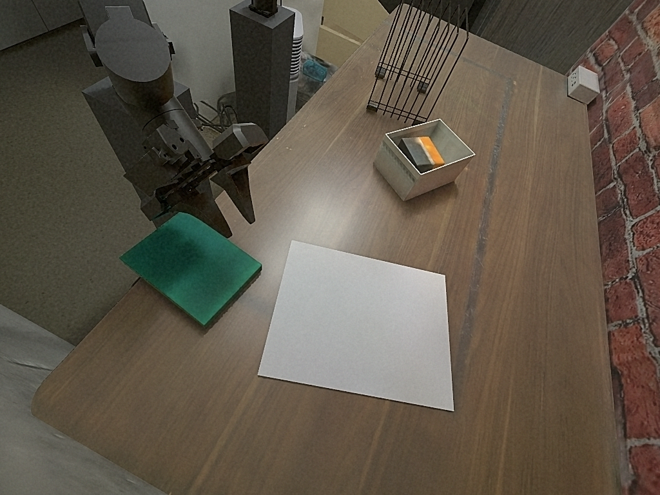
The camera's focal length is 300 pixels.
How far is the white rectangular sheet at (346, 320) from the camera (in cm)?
47.0
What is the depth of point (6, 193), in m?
1.34
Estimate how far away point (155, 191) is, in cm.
37.6
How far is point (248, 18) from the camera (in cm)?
84.7
